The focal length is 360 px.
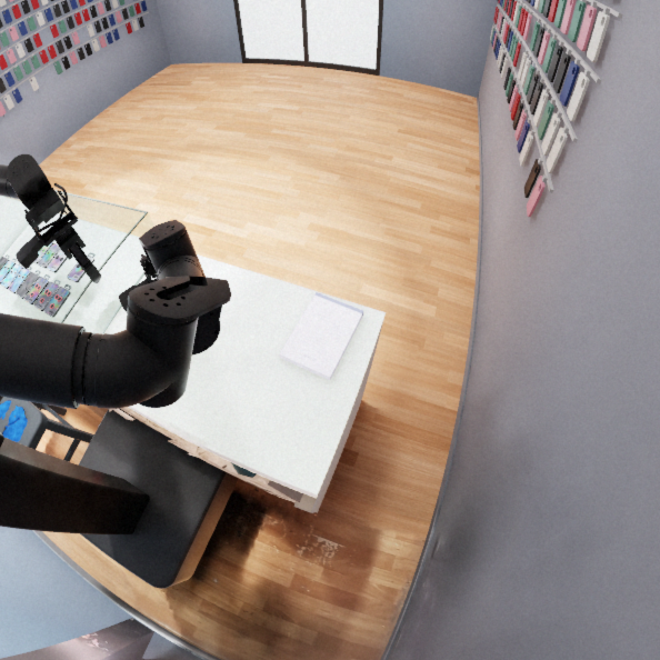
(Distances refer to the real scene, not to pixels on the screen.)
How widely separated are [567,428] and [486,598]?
0.47 m

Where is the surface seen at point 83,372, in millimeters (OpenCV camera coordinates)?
(-231, 46, 287)

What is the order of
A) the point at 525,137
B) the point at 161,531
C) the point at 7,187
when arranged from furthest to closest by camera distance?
the point at 525,137 > the point at 161,531 > the point at 7,187

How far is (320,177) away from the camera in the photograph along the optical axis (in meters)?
2.45

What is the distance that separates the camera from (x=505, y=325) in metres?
1.33

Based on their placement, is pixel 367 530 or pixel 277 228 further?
pixel 277 228

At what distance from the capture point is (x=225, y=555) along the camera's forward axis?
131.5cm

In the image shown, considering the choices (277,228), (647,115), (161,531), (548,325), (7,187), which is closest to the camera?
(647,115)

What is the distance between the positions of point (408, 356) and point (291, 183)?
148.0 centimetres

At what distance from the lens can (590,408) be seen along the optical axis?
0.60 meters

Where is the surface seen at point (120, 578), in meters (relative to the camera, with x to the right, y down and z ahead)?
(-0.925, 1.173, 1.205)

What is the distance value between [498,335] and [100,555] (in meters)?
2.04

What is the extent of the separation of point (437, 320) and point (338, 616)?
4.960 ft

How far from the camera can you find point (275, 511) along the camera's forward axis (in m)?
1.42

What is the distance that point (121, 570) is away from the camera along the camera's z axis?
1.23 meters

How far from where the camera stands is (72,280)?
843 mm

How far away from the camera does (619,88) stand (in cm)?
55.0

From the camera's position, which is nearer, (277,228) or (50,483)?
(50,483)

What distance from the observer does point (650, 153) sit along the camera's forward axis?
46.5 centimetres

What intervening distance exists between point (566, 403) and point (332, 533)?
1091 millimetres

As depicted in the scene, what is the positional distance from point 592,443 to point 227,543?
1405 mm

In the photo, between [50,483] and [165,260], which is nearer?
[165,260]

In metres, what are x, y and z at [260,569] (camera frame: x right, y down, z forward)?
(-0.274, 1.021, 1.293)
